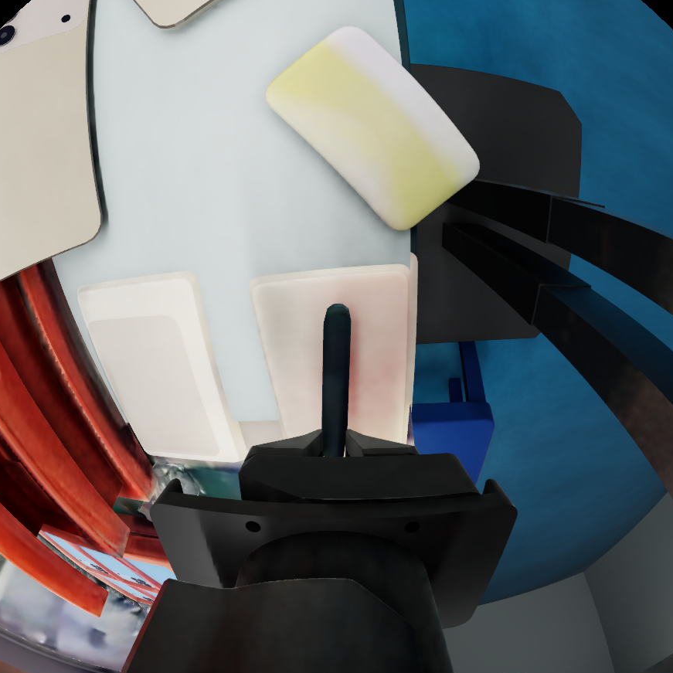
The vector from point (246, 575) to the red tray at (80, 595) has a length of 199 millimetres.
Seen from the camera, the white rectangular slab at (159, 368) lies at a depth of 171 millimetres.
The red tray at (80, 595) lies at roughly 118 millimetres from the camera.
